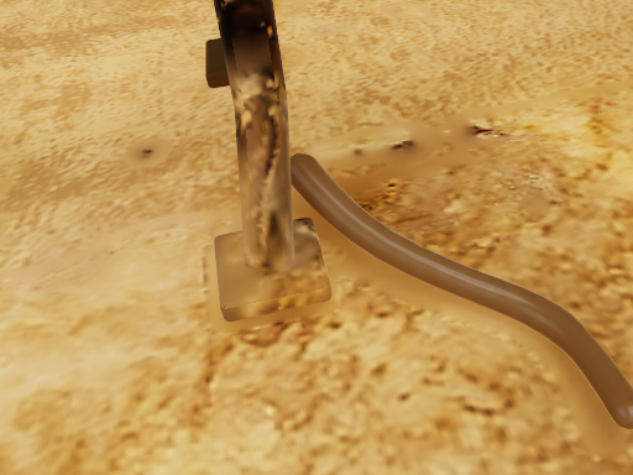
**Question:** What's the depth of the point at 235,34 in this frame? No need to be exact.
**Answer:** 9 in

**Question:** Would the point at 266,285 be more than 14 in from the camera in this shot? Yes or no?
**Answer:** no

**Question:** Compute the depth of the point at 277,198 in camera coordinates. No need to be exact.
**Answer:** 10 in

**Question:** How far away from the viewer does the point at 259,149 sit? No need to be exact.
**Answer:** 10 in

